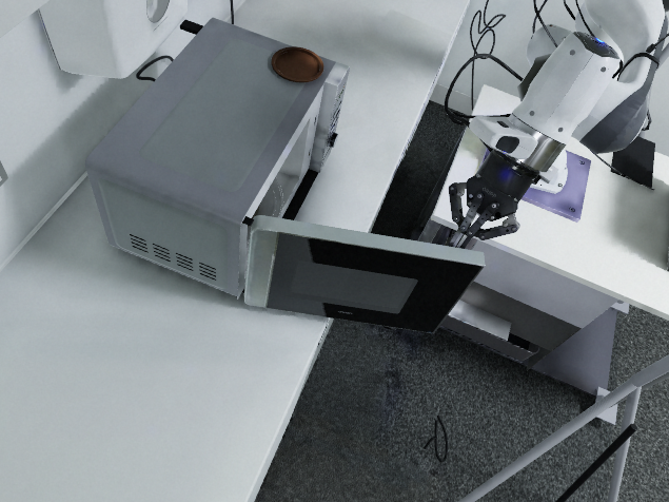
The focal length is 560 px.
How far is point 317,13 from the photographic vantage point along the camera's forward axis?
1571 mm

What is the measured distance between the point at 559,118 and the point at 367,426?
53.90 inches

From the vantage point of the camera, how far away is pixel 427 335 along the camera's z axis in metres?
2.096

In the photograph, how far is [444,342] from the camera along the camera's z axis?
2.094m

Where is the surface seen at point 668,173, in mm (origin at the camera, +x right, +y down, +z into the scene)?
(1022, -237, 1728)

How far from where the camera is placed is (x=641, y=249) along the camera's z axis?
1.539m

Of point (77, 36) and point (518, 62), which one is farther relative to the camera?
point (518, 62)

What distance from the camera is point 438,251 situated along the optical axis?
86.0cm

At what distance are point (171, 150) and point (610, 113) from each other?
656mm

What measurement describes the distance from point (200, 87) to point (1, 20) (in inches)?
22.63

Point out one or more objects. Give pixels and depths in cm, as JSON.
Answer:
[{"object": "silver microwave", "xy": [255, 130], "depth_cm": 93.1}]

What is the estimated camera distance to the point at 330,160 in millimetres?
1272

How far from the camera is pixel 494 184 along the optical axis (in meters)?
0.806

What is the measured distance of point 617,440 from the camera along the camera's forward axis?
3.966 feet

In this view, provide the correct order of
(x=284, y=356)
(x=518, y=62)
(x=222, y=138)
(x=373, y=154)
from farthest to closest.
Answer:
(x=518, y=62) → (x=373, y=154) → (x=284, y=356) → (x=222, y=138)

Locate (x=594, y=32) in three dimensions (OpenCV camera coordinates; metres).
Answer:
(0.554, -0.466, 1.199)

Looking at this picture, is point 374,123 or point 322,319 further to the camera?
point 374,123

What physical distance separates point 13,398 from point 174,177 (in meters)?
0.438
